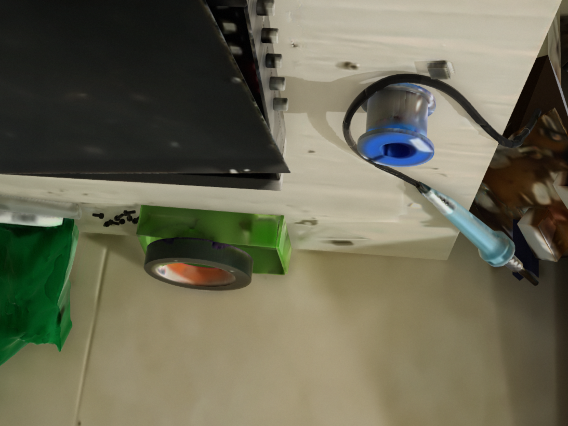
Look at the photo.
**Question:** Find the distance between the green tray @ (240,229) and the camera. I need it in m. Round it. Reply in plain English.
**Answer:** It's about 0.75 metres away.

**Question:** Find the depth of the translucent plastic tube @ (6,203). I need it in m. Round it. Reply in plain English.
**Answer:** Roughly 0.77 metres from the viewpoint.

**Question:** Report the depth value at the blue solder spool @ (396,110). I need it in m. Round it. Reply in plain English.
**Answer:** Approximately 0.51 metres.

**Question:** Is the light blue soldering iron @ (487,240) further away from the camera than the spot at (188,166)? Yes or no?
**Answer:** Yes

